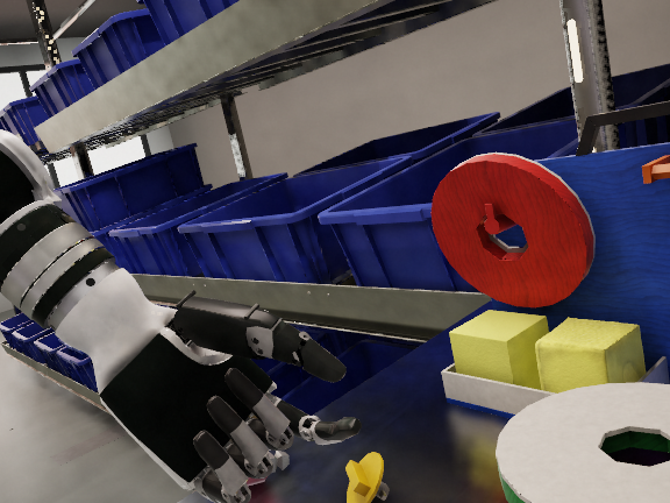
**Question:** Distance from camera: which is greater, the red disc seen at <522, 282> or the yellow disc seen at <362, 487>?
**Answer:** The red disc

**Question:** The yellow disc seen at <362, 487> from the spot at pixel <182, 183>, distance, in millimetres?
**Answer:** Around 1794 mm

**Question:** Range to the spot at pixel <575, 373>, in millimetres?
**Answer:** Around 426 mm

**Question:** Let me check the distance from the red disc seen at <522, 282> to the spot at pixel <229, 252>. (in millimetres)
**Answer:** Around 909 mm

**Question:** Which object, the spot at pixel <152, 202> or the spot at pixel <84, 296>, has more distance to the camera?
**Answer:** The spot at pixel <152, 202>

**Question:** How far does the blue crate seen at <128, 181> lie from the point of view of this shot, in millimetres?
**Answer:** Around 1899 mm

